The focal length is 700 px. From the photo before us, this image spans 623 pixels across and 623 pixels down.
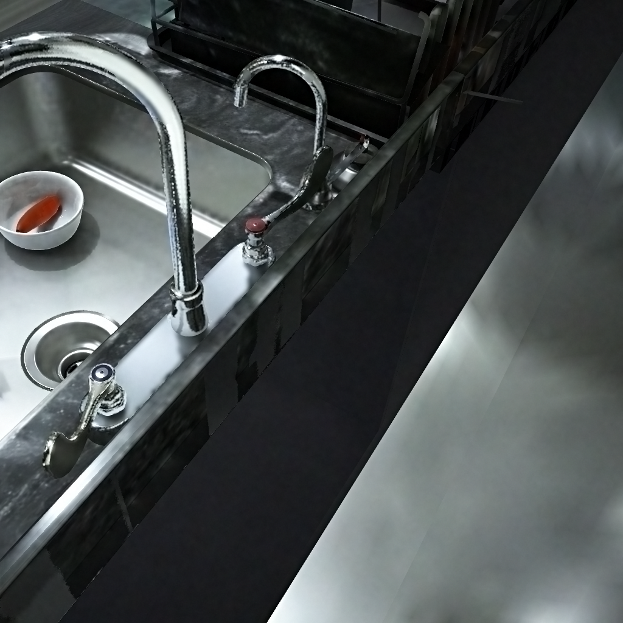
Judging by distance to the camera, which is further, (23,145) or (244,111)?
(23,145)

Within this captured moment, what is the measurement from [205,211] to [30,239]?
224mm

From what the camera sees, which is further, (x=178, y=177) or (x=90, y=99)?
(x=90, y=99)

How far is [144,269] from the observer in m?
0.891

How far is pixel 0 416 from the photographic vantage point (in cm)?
74.4

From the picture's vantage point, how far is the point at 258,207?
2.509 ft

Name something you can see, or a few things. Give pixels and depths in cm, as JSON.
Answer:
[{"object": "faucet handle", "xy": [98, 381], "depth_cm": 53.1}, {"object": "faucet spout", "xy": [44, 52], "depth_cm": 40.5}]

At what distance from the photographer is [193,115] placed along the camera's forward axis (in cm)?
86.5

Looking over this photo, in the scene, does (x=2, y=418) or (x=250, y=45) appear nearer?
(x=2, y=418)

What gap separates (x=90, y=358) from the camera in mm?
622

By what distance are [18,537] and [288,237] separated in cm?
38.3

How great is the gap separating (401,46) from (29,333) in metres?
0.538

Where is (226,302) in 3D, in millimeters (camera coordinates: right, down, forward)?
(-78, -8, 642)

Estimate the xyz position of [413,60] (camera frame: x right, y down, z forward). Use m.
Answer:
(0.112, -0.277, 0.768)

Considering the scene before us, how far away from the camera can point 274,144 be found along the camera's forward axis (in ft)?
2.752

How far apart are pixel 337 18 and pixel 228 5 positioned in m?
0.149

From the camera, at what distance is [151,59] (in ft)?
3.080

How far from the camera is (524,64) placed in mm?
1064
